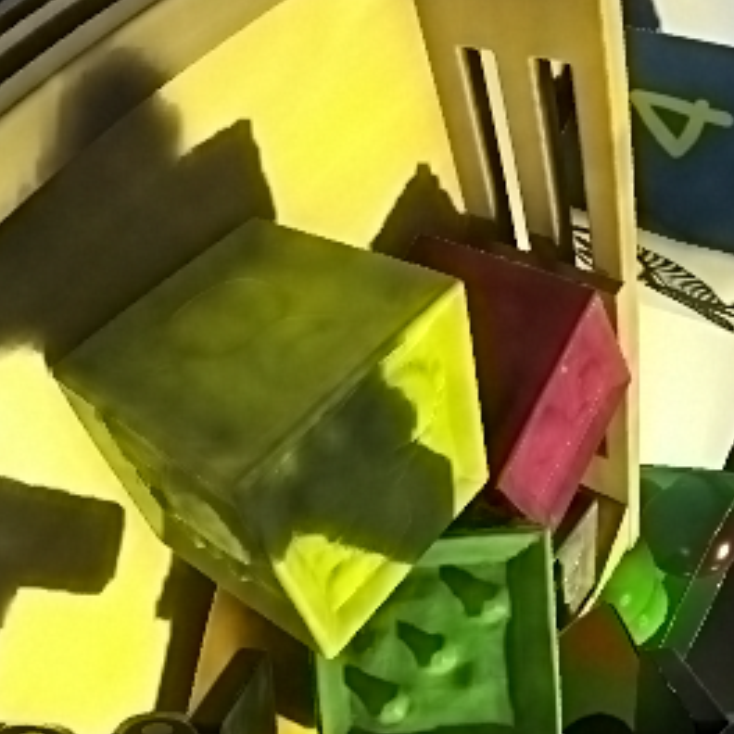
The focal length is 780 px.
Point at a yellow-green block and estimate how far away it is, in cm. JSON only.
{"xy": [259, 471], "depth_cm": 10.5}
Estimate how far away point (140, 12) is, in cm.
6.7
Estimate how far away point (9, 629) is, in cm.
13.8
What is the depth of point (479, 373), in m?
0.184
